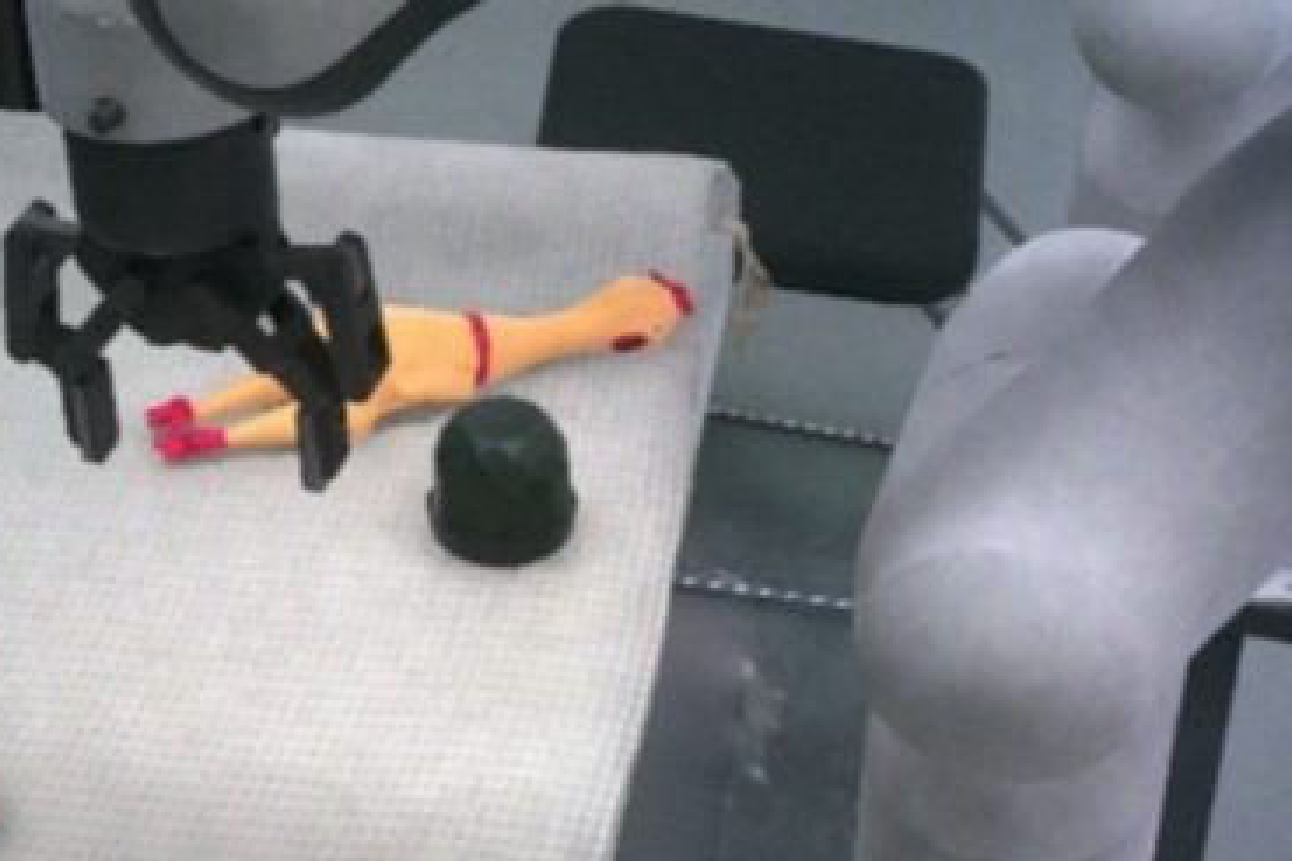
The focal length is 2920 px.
<question>How wide must the gripper open to fit around the dark green cup, in m? Use a full sentence.</question>
<answer>The span of the dark green cup from edge to edge is 0.07 m.</answer>
<question>distance from camera to the black lid, in m? Tell me briefly.</question>
<answer>The scene depth at the black lid is 1.57 m.</answer>
